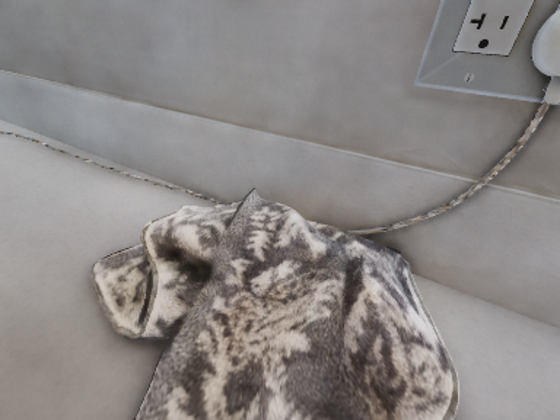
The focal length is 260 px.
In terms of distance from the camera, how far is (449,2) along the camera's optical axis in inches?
6.79

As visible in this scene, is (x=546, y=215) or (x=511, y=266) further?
(x=511, y=266)

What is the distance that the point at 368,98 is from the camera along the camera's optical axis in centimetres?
22.2

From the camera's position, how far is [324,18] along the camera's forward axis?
0.214 m

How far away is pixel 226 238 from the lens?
0.196 meters

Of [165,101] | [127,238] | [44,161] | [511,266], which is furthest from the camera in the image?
[44,161]

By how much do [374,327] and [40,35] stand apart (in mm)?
608

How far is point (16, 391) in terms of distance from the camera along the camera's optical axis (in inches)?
5.34

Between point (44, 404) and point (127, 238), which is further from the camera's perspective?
point (127, 238)

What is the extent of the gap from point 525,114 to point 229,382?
0.261m

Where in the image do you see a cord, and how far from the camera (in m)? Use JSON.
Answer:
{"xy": [544, 110], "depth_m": 0.163}

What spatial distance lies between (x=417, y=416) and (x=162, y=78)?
39.3 centimetres

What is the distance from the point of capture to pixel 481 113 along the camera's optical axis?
7.47 inches

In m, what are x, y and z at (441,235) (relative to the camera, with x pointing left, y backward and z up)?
(-0.143, -0.227, -0.022)

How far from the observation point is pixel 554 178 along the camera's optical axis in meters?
0.184

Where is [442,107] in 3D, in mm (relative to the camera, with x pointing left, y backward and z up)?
(-127, -200, 81)

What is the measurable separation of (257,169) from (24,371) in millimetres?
234

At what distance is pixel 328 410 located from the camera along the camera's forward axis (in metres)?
0.115
